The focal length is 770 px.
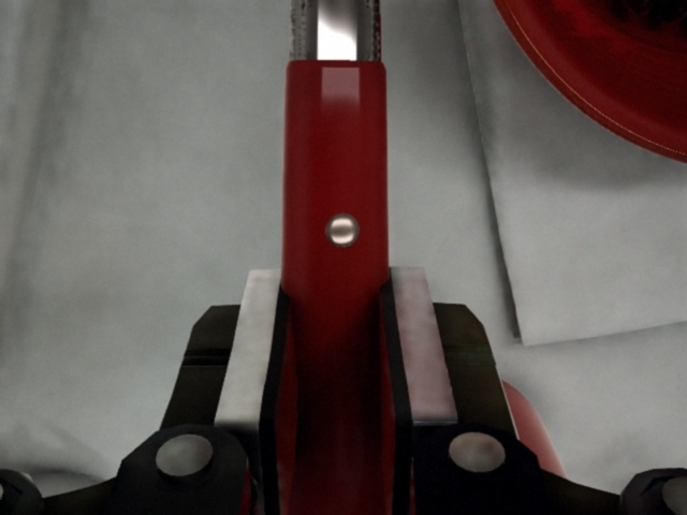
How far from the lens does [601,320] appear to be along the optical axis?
25.6 centimetres

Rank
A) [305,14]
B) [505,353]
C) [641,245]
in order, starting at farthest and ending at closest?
1. [505,353]
2. [641,245]
3. [305,14]

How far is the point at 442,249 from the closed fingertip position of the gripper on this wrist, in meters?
0.140

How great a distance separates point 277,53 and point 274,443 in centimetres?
16.6

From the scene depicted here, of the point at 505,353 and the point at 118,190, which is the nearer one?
the point at 118,190

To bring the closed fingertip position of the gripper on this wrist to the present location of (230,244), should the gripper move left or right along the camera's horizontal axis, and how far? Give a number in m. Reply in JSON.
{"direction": "left", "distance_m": 0.036}

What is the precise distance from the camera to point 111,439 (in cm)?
27.9

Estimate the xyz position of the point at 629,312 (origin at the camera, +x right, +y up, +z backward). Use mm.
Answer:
(96, -18, -256)

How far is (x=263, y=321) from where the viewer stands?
9.7 centimetres

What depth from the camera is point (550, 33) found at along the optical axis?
168 millimetres

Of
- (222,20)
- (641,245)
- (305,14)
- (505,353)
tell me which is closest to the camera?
(305,14)

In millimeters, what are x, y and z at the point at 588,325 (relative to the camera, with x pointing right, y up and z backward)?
(82, -23, -257)

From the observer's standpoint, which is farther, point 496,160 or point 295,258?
point 496,160

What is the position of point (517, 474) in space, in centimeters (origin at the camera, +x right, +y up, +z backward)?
(1.6, -2.0, -7.0)

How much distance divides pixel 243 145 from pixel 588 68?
0.107 meters

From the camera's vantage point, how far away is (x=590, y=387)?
274 mm

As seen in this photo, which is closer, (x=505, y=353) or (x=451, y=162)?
(x=451, y=162)

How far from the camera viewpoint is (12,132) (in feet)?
0.696

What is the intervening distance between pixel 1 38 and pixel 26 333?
4.15 inches

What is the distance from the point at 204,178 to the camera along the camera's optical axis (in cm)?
24.0

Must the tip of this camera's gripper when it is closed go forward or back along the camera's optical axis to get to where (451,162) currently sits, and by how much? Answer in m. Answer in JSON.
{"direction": "forward", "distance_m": 0.124}

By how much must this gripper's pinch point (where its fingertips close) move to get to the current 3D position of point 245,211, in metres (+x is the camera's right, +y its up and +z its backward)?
(-0.030, 0.025, -0.129)

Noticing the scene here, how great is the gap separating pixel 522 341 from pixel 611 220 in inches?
1.94

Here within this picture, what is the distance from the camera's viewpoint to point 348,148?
0.326 feet

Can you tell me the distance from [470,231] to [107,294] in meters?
0.122

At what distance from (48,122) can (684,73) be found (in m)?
0.180

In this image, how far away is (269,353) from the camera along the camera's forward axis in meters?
0.091
